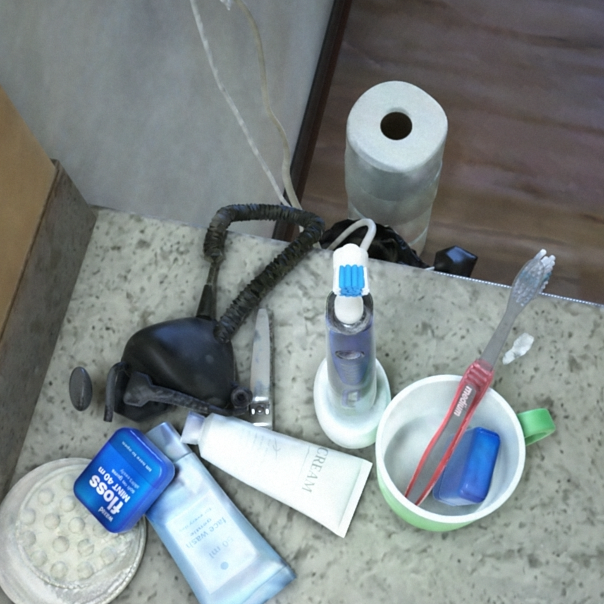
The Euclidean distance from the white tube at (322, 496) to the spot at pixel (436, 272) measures 16 cm.
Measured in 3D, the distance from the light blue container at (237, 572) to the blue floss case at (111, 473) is 9 cm.
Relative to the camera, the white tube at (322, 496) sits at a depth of 53 cm.
